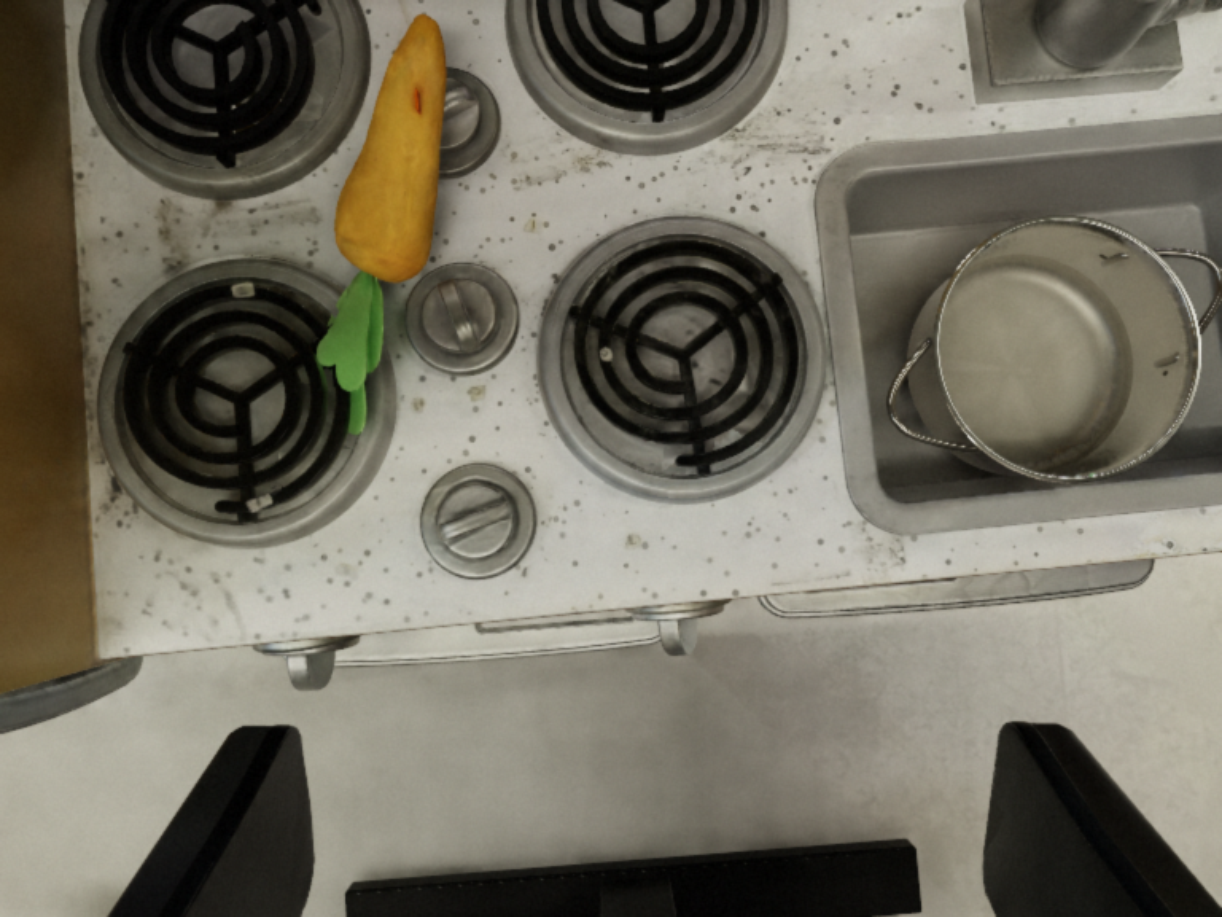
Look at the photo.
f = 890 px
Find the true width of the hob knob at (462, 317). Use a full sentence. To grasp the hob knob at (462, 317), the gripper must open about 3.6 centimeters.
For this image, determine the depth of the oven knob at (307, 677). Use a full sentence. The oven knob at (307, 677) has a depth from the camera of 44.1 centimeters.
